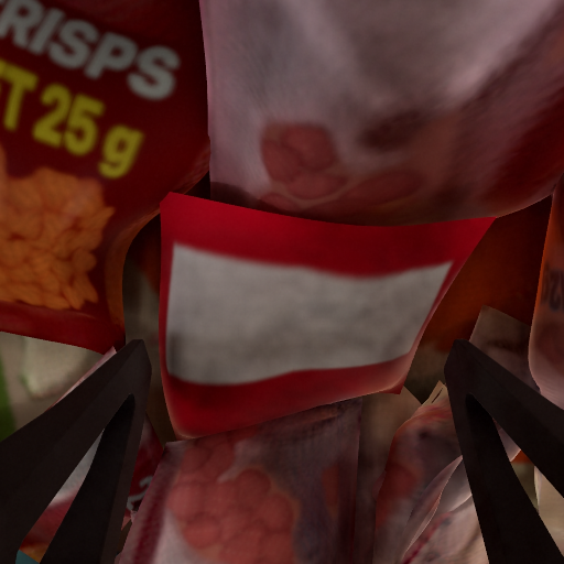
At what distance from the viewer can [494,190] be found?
0.104m

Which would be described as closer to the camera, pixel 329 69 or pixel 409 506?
pixel 329 69

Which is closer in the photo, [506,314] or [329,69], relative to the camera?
[329,69]

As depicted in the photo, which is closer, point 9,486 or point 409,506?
point 9,486

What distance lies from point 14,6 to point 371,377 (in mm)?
131

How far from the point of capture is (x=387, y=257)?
0.098 metres

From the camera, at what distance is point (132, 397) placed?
11.1cm

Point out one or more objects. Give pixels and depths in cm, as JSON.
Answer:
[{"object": "red packet", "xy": [328, 294], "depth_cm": 10.3}, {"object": "pink packet", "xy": [398, 528], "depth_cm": 14.7}]

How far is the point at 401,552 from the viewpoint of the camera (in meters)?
0.149

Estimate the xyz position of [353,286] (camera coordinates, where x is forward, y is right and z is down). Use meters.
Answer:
(0.100, 0.017, 0.001)

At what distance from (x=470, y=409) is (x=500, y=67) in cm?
8.2

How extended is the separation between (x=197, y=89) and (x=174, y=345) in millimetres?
68

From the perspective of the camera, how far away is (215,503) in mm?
126

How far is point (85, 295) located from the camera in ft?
0.391

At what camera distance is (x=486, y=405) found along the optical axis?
0.328 ft

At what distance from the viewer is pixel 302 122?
75 millimetres

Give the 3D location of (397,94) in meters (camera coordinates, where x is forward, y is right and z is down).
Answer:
(0.068, 0.019, -0.031)
